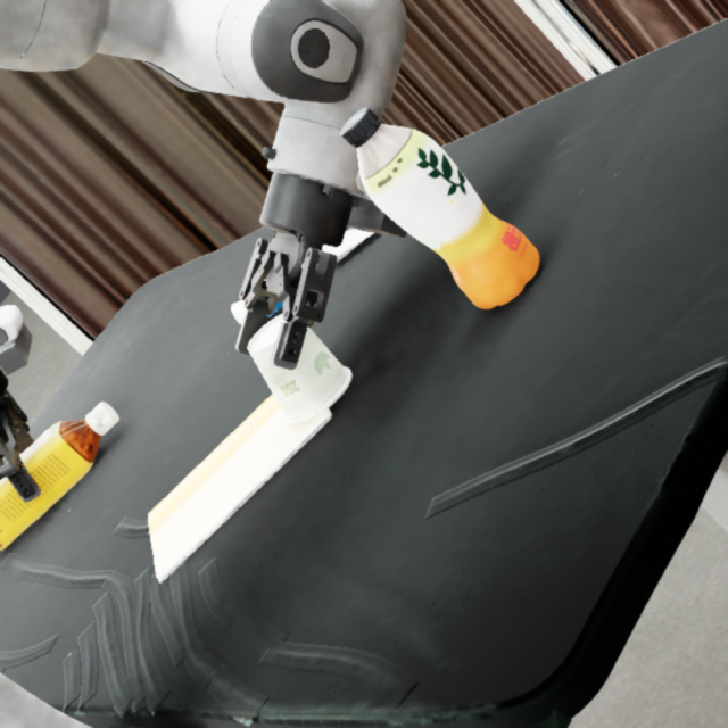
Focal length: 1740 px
The distance between the lens and the spot at 452,552 is 116.2 cm.
The distance between the lens and the white folded sheet at 184,514 is 158.9 cm.
The distance between the lens and the drink bottle at 406,157 is 134.2 cm.
